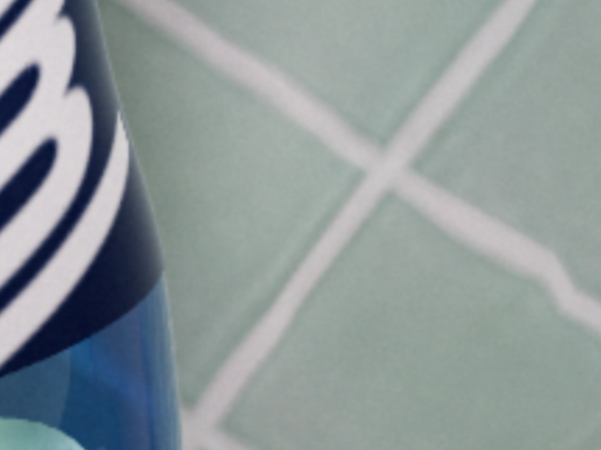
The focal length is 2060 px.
- Estimate how far from the lens the spot at (479, 149) is.
- 24.9 cm
- How much is the distance from the spot at (538, 15) to the spot at (116, 258)?
- 7.5 cm
- What's the distance between the spot at (443, 216) and the spot at (57, 440)?
- 7.8 cm
- Quick one: the spot at (57, 440) or the spot at (465, 202), which is farther out from the camera?
- the spot at (465, 202)
- How far is the spot at (116, 258) from where the picture was taken?
- 19.3 cm
